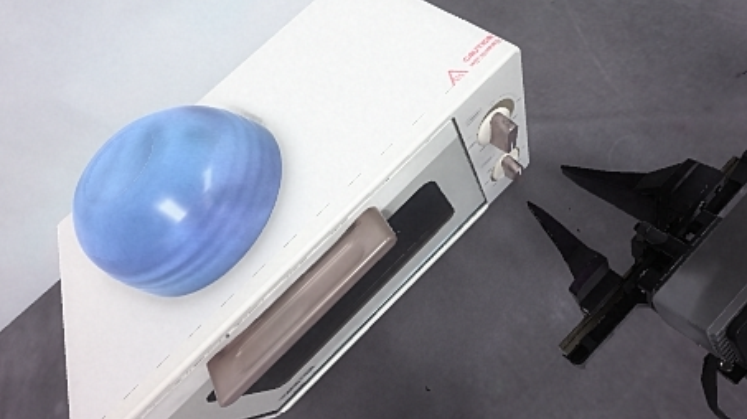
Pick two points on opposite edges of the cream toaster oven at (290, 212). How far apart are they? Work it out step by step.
Real size ~ 35.0 cm
Opposite edges: (69, 406), (494, 35)
Size in pixels = sqrt((494 - 69)**2 + (406 - 35)**2) = 564 px
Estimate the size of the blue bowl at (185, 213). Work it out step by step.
Real size ~ 11.5 cm
Opposite edges: (130, 286), (219, 108)
Size in pixels = sqrt((219 - 130)**2 + (286 - 108)**2) = 199 px
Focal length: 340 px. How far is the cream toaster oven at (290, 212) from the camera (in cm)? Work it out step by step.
Depth = focal length * real size / size in pixels = 340 * 35.0 / 564 = 21.1 cm
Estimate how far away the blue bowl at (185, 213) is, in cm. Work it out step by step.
Depth = focal length * real size / size in pixels = 340 * 11.5 / 199 = 19.6 cm
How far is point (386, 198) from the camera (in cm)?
22.4
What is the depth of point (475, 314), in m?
0.340
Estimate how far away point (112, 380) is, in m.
0.202
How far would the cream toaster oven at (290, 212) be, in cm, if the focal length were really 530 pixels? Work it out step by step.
Depth = focal length * real size / size in pixels = 530 * 35.0 / 564 = 32.9 cm
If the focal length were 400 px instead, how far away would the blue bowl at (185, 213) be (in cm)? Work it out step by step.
Depth = focal length * real size / size in pixels = 400 * 11.5 / 199 = 23.1 cm
